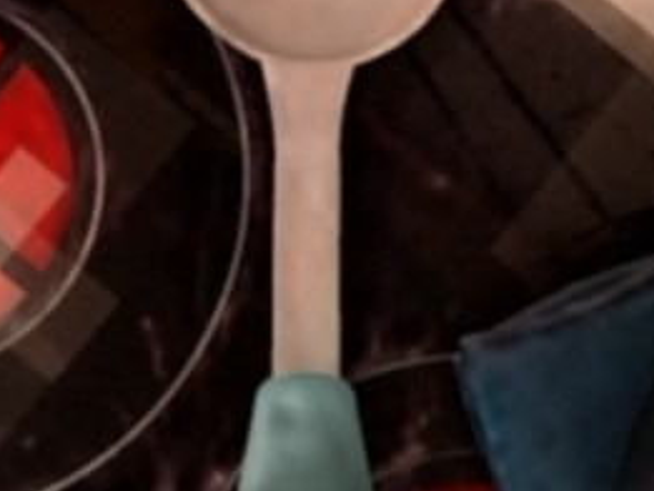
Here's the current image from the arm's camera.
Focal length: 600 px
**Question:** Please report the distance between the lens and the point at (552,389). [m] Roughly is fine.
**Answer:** 0.09 m.

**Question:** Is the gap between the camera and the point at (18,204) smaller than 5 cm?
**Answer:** No.

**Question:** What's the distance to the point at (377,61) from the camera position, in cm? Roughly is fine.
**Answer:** 9 cm.

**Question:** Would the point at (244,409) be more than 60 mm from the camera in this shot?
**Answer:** Yes.

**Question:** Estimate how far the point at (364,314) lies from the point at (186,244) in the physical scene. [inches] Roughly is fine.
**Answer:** 1 in.

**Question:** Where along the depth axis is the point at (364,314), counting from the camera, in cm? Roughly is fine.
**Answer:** 10 cm.

